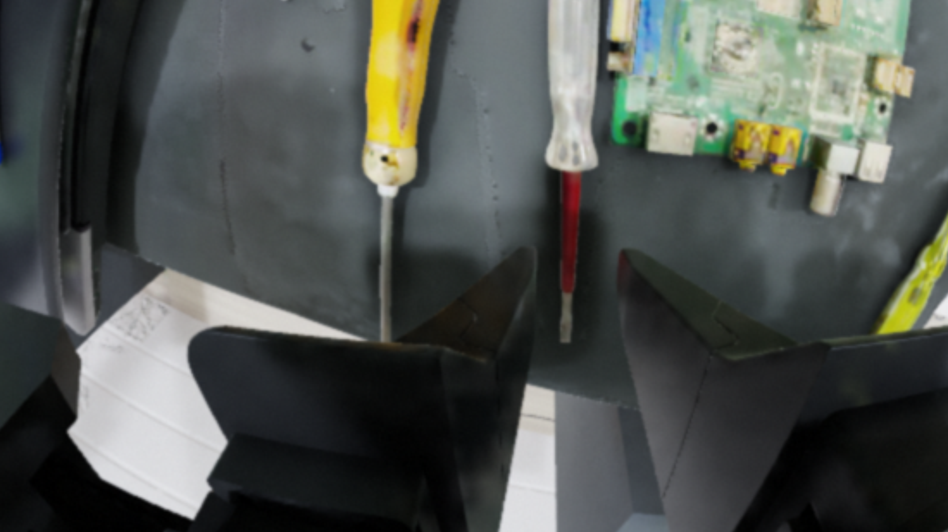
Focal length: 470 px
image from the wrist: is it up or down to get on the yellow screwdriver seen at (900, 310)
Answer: Down
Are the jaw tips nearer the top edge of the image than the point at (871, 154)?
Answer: No
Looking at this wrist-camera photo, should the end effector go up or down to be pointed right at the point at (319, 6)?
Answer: Up
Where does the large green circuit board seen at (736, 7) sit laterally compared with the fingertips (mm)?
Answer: Right by 49 mm
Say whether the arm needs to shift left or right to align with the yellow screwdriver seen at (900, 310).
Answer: Right
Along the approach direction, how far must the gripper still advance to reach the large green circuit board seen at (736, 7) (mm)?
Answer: Roughly 37 mm
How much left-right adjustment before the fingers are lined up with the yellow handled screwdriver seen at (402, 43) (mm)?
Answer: Left by 45 mm
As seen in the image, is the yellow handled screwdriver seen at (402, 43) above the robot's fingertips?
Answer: Yes
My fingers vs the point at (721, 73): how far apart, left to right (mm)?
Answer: Right by 45 mm
